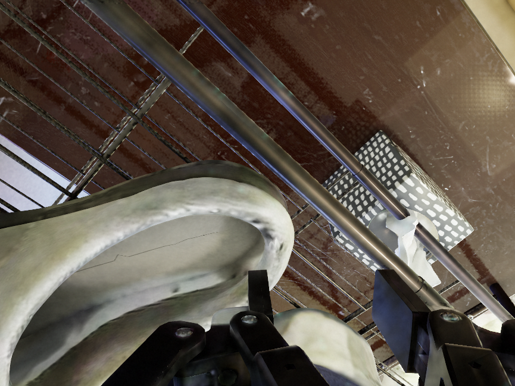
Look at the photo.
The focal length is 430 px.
1. Determine whether pixel (33, 261) is positioned to the right of the gripper in the frame. (Y/N)
N
2. Suppose you drive the end effector forward by 0.9 m. Would you still come up short of pixel (439, 78)? (Y/N)
N
3. distance left right from fingers to pixel (439, 78), in metres?
About 0.207 m to the right.
4. What's the remaining forward stroke to pixel (33, 261), in metres?
Looks like 0.025 m.
5. how far from pixel (311, 170) are the gripper tips right now
In metres, please.
My estimate: 0.421 m.
